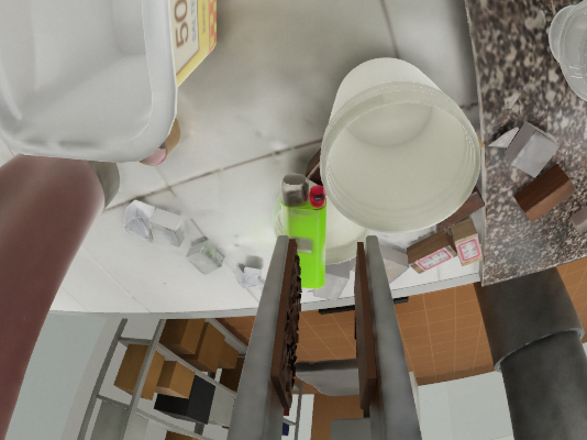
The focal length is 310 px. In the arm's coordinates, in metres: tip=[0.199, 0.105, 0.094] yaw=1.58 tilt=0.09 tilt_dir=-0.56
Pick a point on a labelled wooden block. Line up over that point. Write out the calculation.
Labelled wooden block: at (471, 241)
Going straight down, the gripper lands at: (335, 167)
Offset right in the picture ≈ 0.087 m
Offset up in the picture ≈ -0.052 m
Picture right, in the arm's axes = (cos(yaw), sin(yaw)) = (cos(1.58), sin(1.58)) = (-0.009, 1.000)
Picture up, in the arm's axes = (-sin(yaw), cos(yaw)) = (-1.000, -0.009)
Move = offset right × picture right + offset up × picture up = 0.087 × (-0.009, 1.000) + (-0.052) × (-1.000, -0.009) = (0.051, 0.087) m
New position = tip + move = (0.199, 0.105) + (0.051, 0.087) = (0.250, 0.192) m
Length of the move = √(0.051² + 0.087²) = 0.101 m
Lined up before moving (within 0.02 m)? 0.101 ≥ 0.02, so no
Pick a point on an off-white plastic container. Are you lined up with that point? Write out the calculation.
Off-white plastic container: at (422, 169)
Going straight down, the gripper lands at: (335, 167)
Offset right in the picture ≈ 0.040 m
Offset up in the picture ≈ 0.009 m
Picture right, in the arm's axes = (cos(yaw), sin(yaw)) = (cos(1.58), sin(1.58)) = (-0.009, 1.000)
Picture up, in the arm's axes = (-sin(yaw), cos(yaw)) = (-1.000, -0.009)
Move = offset right × picture right + offset up × picture up = 0.040 × (-0.009, 1.000) + 0.009 × (-1.000, -0.009) = (-0.009, 0.040) m
New position = tip + move = (0.199, 0.105) + (-0.009, 0.040) = (0.190, 0.145) m
Length of the move = √((-0.009)² + 0.040²) = 0.041 m
Lined up (within 0.02 m)? 0.041 ≥ 0.02, so no
